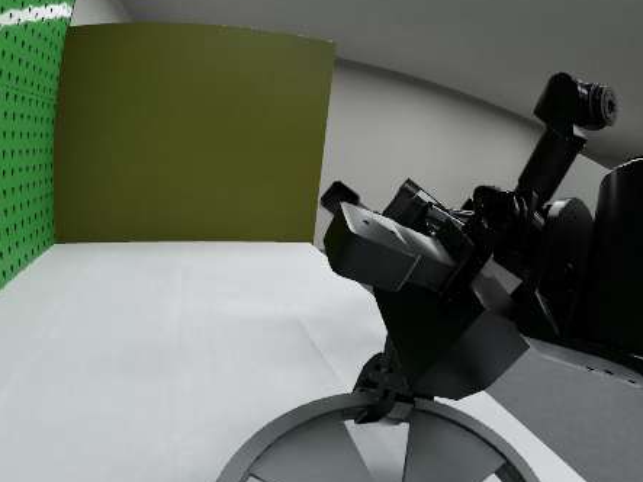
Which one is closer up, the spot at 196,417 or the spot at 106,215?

The spot at 196,417

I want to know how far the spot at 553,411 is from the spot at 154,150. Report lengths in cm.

About 217.0cm

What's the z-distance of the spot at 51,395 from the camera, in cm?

About 34.5cm

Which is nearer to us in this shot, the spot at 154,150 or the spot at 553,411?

The spot at 154,150

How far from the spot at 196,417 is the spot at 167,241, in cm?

About 87.4cm

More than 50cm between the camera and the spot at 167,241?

Yes

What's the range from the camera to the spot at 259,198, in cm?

About 121.1cm

